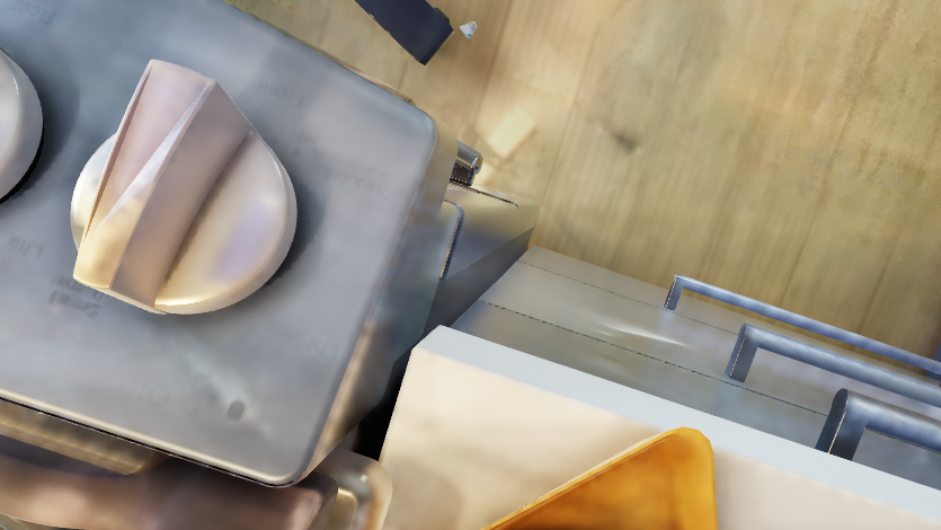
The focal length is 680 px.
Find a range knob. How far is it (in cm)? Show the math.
Location: (157, 205)
Endpoints: (128, 303), (244, 115)
Span in pixels = √((244 - 128)² + (303 - 115)²) = 221 px
Actual span ≈ 5.2 cm
Depth = focal length · actual span / span in pixels = 680 · 5.2 / 221 = 16.0 cm
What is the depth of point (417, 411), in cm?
20.2
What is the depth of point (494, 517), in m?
0.207
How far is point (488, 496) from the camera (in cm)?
20.6
